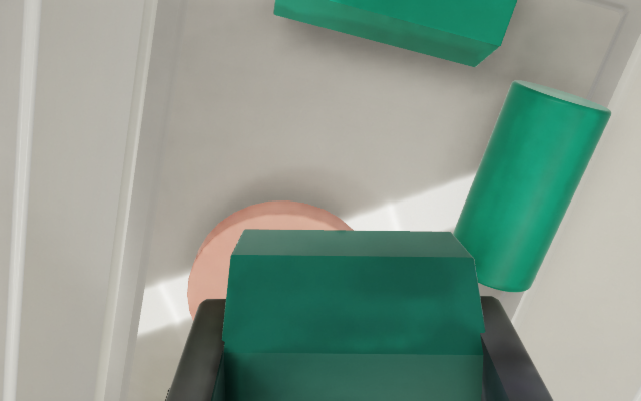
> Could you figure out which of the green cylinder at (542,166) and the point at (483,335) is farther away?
The green cylinder at (542,166).
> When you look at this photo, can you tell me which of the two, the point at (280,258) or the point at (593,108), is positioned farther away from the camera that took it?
The point at (593,108).
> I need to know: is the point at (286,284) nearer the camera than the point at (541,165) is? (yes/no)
Yes.
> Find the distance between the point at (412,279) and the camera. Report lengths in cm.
9.0 cm.
